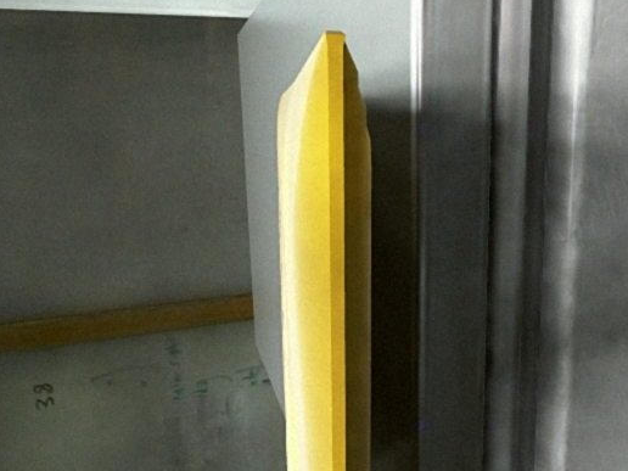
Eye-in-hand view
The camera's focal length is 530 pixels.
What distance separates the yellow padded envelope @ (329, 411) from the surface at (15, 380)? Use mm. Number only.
1081
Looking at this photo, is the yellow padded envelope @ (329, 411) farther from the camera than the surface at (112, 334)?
No.
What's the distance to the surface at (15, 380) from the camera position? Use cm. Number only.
99.2
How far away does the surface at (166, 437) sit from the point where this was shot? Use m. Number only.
1.123
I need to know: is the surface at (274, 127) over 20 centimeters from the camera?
Yes.
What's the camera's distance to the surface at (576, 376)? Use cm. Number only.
21.7
